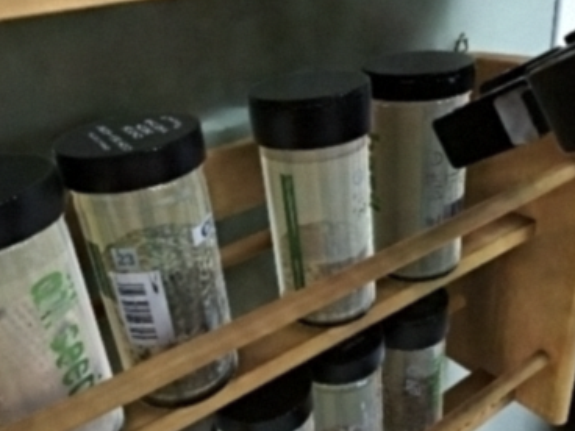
**Question:** Looking at this photo, what's the depth of the point at (535,217)? Answer in inches.
**Answer:** 12.6 inches

**Question:** What is the distance between the point at (535,217) and the point at (8,91), measured point to point? Answer in inches.
**Answer:** 11.0 inches

**Question:** Which one is deeper in the image, the point at (488,74) or the point at (171,19)?
**Answer:** The point at (488,74)

**Question:** What depth does the camera see the point at (8,91) at? Answer in inches.
**Answer:** 8.0 inches

**Question:** Give the depth of the point at (344,131) relative to the camera. Answer in inches.
**Answer:** 8.1 inches

**Question:** How far off is the point at (269,403) from whoever took this picture? Answer in inches.
**Answer:** 9.5 inches

**Question:** Less than 6 inches between the lens and the point at (252,413)?
**Answer:** No

